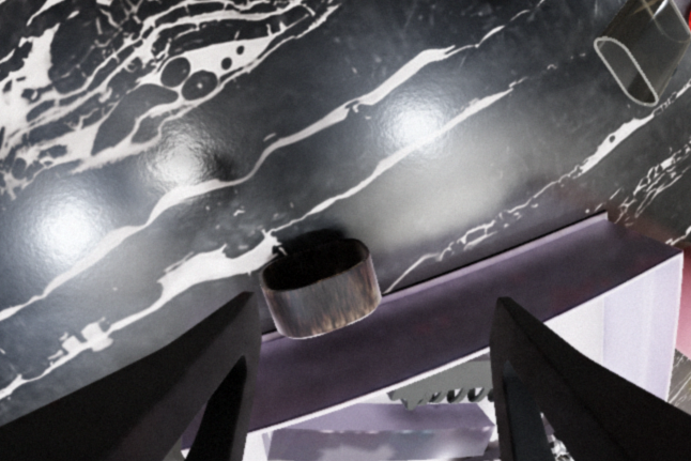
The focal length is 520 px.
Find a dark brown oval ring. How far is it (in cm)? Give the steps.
Pixel: (329, 279)
Edges: (268, 306), (374, 271)
Size in the image = √((374 − 268)² + (306 − 271)²) = 112 px
Actual size ≈ 4.1 cm
Distance = focal length × actual size / size in the image = 520 × 4.1 / 112 = 19.0 cm
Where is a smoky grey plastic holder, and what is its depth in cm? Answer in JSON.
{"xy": [645, 55], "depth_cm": 21.9}
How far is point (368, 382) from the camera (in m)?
0.174
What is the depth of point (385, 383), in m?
0.171
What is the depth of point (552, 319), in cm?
18.5
